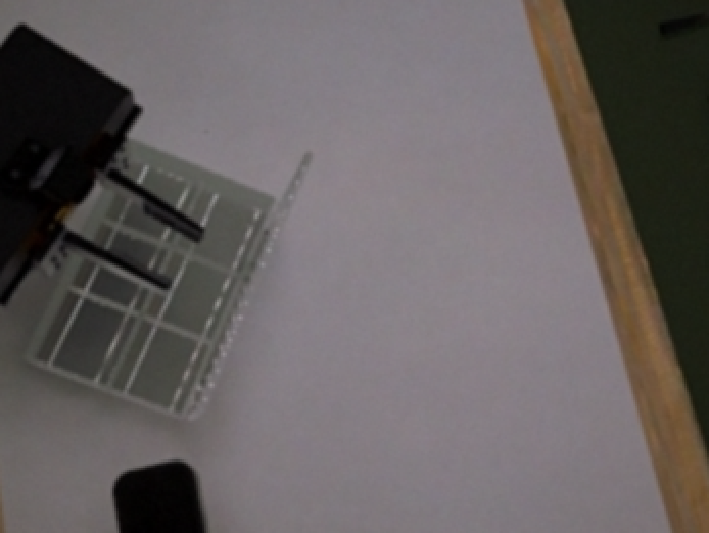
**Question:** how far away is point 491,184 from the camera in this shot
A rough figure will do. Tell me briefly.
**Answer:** Roughly 78cm from the viewpoint.

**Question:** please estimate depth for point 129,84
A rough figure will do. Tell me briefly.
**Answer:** Its depth is about 77cm.

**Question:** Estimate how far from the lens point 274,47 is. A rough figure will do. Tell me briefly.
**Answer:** 79cm.

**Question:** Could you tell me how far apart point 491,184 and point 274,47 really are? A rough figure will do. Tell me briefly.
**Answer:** Somewhere around 22cm.

